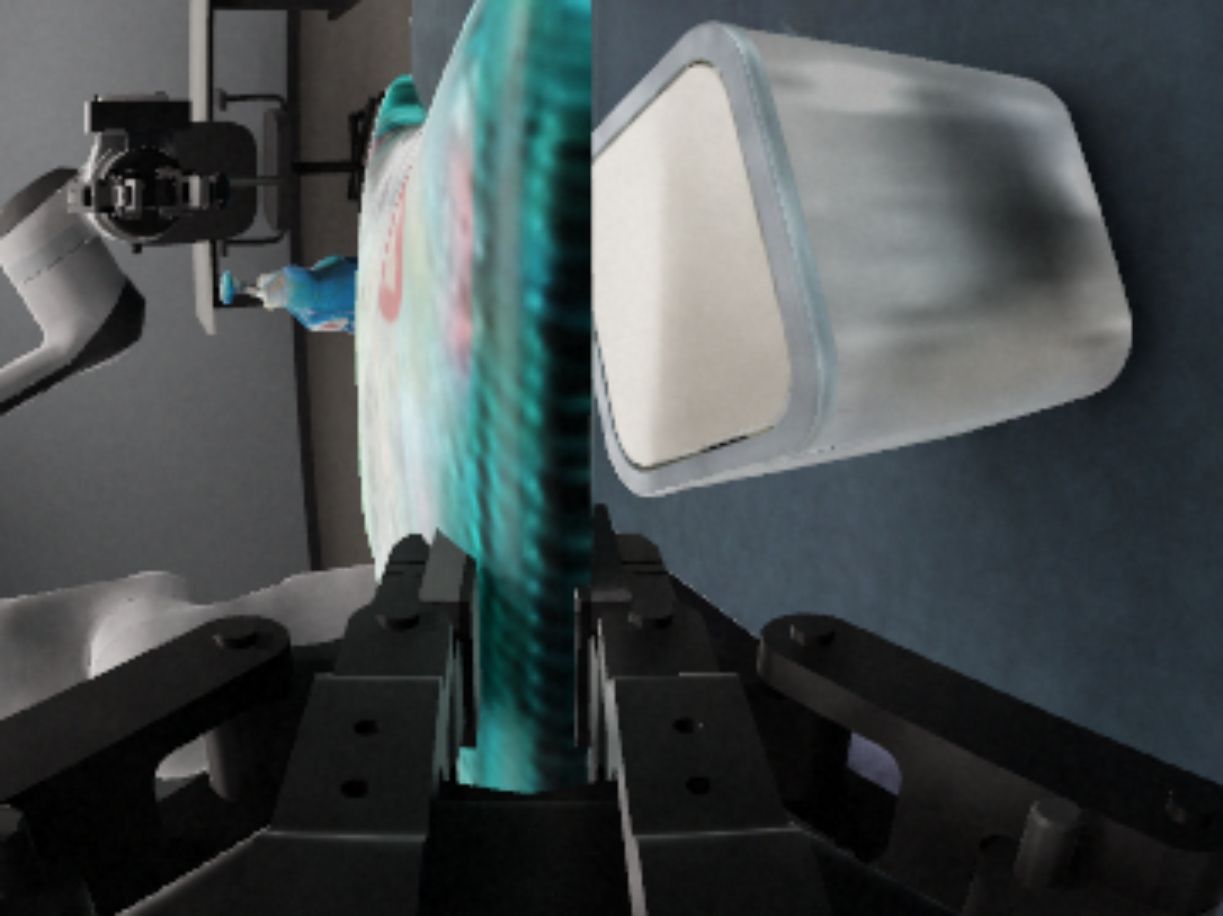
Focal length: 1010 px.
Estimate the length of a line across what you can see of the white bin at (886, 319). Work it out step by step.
True size ≈ 13.1 cm
Opposite edges: (799, 37), (882, 449)
Apparent size = √((882 − 799)² + (449 − 37)²) = 420 px
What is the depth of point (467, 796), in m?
0.083
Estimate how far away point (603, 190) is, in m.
0.376
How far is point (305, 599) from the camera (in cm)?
70.6
